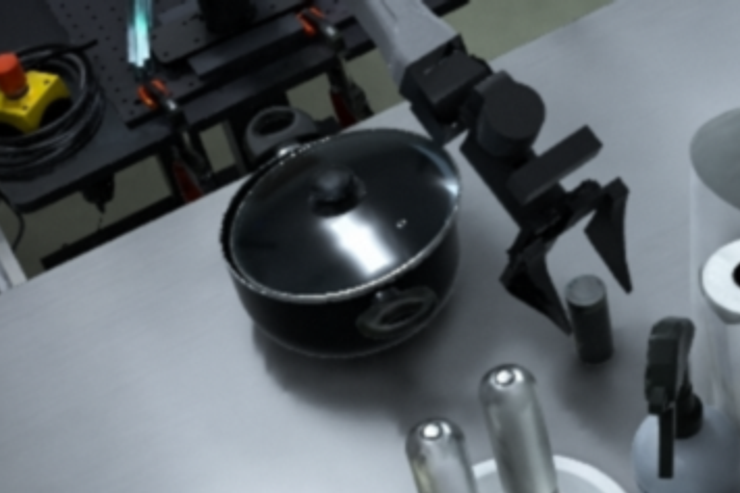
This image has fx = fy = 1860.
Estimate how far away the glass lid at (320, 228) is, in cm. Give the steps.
Physical size ≈ 24.6 cm
Endpoints: (238, 270), (455, 161)
Size in pixels = √((455 - 238)² + (270 - 161)²) = 243 px
Depth = focal length × physical size / size in pixels = 1860 × 24.6 / 243 = 188.3 cm
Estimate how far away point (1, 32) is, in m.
2.326
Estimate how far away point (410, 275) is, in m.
1.843
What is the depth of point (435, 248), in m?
1.858
